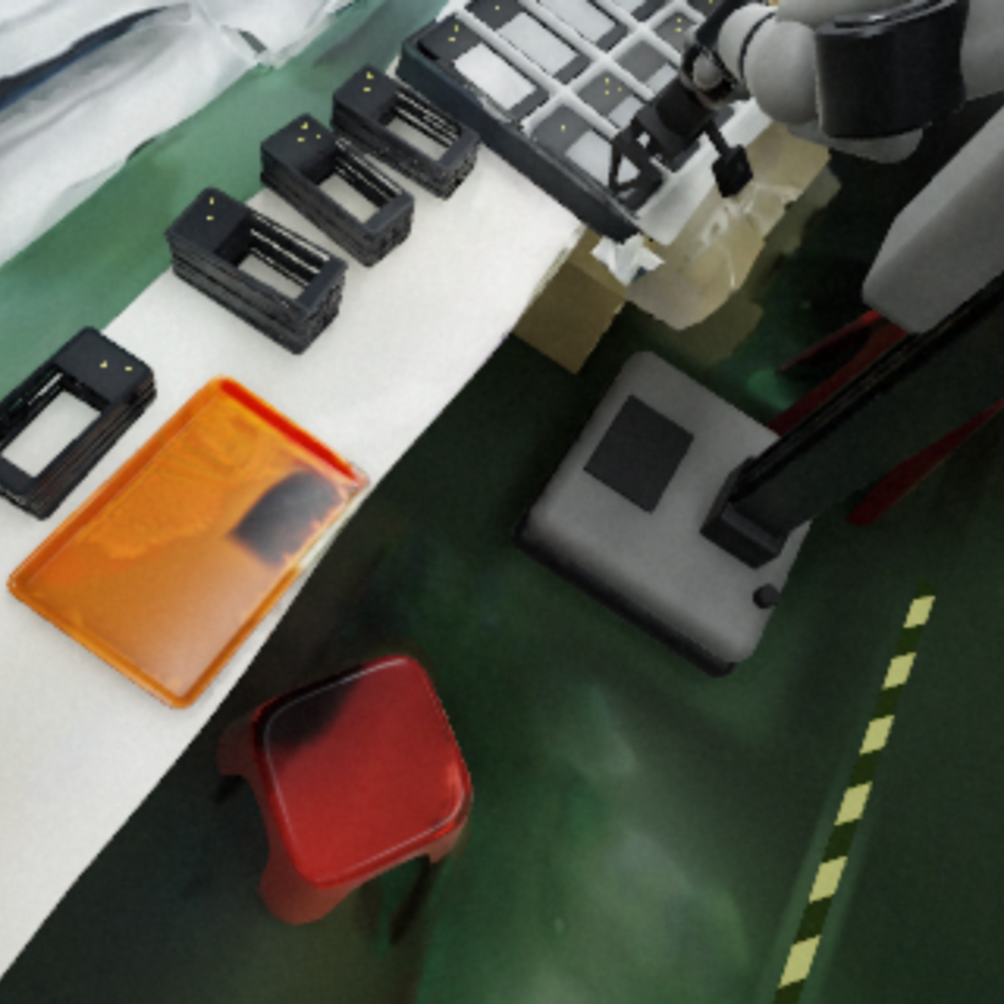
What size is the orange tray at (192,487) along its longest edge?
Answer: About 0.278 meters, I think.
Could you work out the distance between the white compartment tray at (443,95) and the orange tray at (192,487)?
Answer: It comes to 0.588 meters.
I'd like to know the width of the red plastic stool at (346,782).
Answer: It measures about 0.252 meters.
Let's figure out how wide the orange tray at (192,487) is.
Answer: Close to 0.194 meters.
